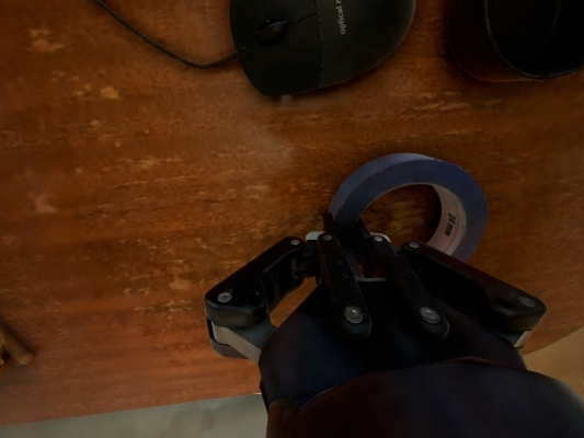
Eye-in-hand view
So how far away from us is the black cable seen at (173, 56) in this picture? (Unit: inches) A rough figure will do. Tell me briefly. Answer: 6in.
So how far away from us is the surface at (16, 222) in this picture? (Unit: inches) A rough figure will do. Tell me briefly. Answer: 8in.
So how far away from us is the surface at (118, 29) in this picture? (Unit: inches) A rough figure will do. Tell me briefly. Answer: 6in.
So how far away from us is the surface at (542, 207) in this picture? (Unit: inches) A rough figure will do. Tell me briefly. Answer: 7in.
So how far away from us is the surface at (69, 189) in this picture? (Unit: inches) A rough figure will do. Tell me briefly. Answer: 7in.
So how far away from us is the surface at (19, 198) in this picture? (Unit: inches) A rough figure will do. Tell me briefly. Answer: 7in.
